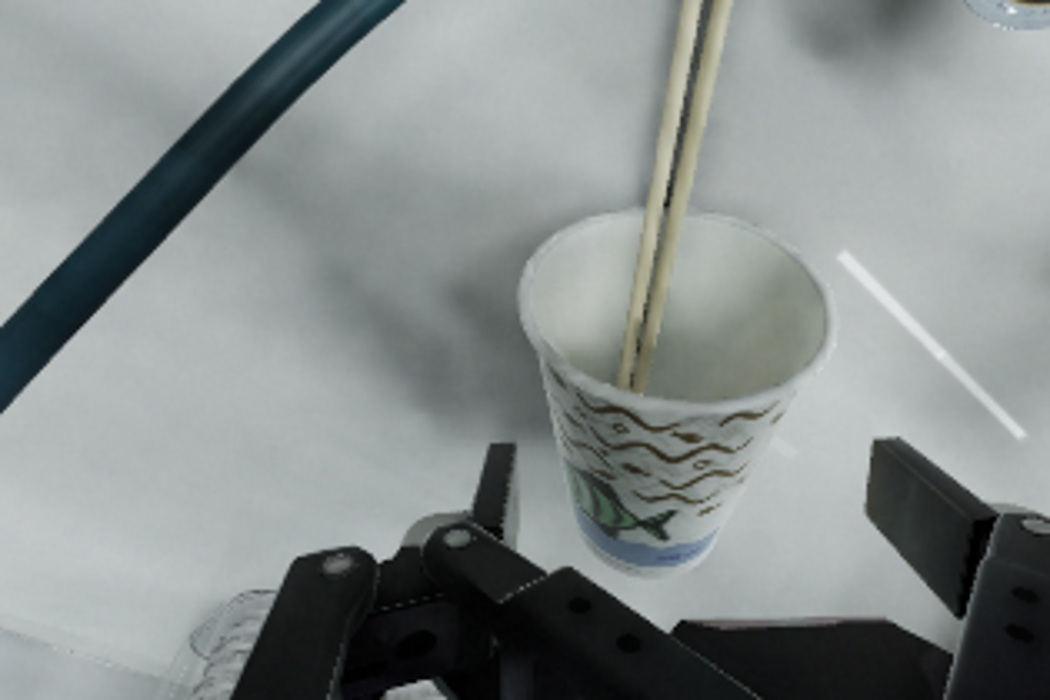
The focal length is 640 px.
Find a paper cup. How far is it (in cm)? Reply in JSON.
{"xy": [748, 358], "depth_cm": 22.4}
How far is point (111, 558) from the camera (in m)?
0.309
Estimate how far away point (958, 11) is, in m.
0.184
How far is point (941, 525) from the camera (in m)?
0.126
